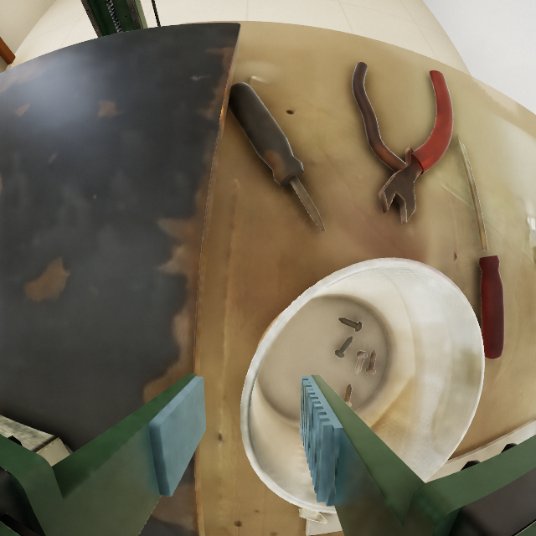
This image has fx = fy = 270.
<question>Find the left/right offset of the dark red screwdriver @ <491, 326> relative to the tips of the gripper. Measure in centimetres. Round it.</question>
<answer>18 to the right</answer>
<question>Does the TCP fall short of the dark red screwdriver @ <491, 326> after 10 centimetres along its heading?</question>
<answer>no</answer>
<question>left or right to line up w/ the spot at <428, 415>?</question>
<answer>right</answer>
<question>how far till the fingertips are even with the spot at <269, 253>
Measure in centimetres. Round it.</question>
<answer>7</answer>
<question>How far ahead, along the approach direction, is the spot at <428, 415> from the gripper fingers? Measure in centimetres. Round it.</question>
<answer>2</answer>
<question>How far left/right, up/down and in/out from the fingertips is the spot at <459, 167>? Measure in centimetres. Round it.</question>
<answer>18 to the right, 16 up, 8 forward</answer>
